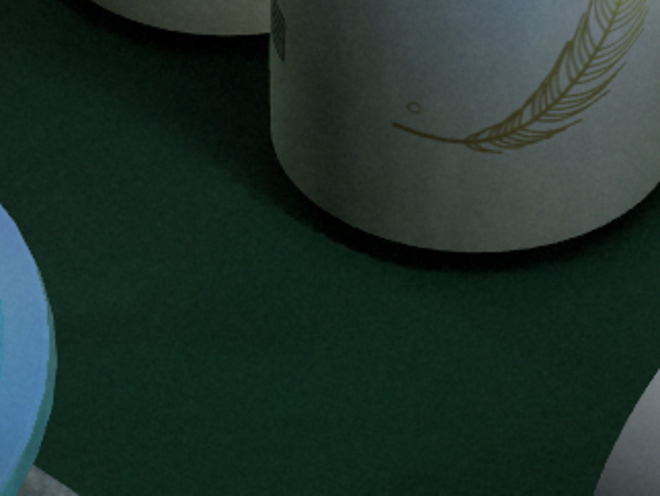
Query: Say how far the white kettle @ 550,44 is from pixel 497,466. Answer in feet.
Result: 0.5
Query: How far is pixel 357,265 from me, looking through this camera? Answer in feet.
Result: 4.4
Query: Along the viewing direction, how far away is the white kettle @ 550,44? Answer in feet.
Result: 4.2
